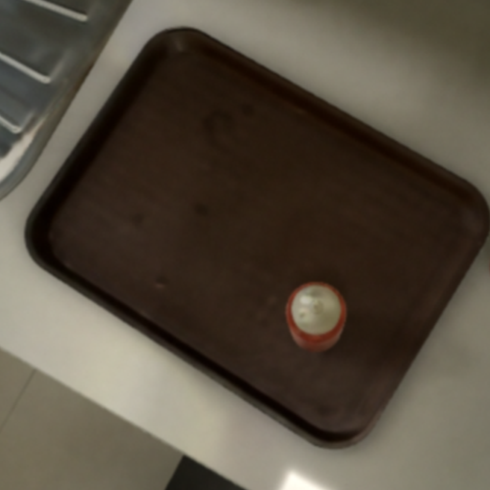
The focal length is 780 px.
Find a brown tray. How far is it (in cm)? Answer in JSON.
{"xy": [238, 170], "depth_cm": 82.9}
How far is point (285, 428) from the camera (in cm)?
77.9
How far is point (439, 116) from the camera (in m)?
0.827
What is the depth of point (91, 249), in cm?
82.6
